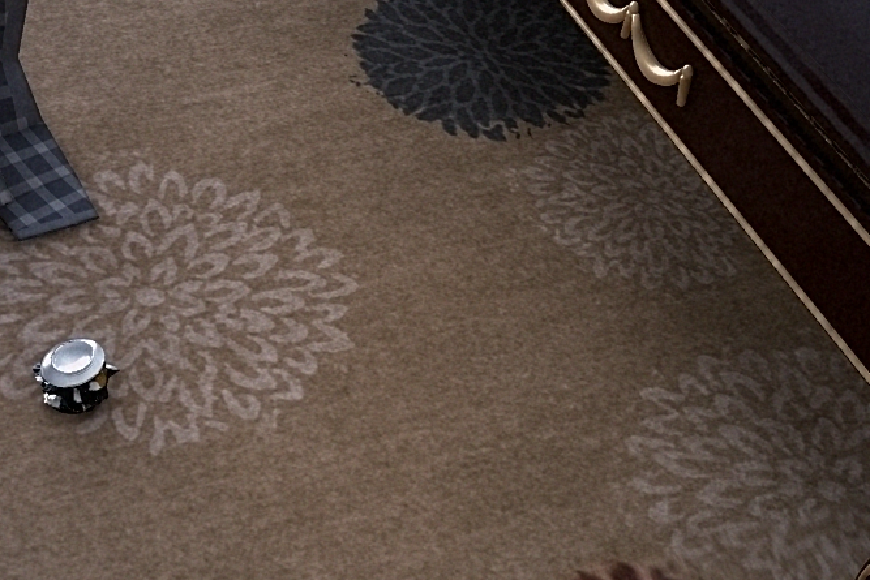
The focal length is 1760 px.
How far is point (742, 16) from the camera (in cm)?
153.5
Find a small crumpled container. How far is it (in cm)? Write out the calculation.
Location: (65, 372)
Edges: (45, 401), (104, 353)
Apparent size = √((104 - 45)² + (401 - 353)²) = 76 px
Real size ≈ 7.8 cm
Depth = focal length × real size / apparent size = 1760 × 7.8 / 76 = 180.6 cm
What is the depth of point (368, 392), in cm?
180.3
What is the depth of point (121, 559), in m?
1.628
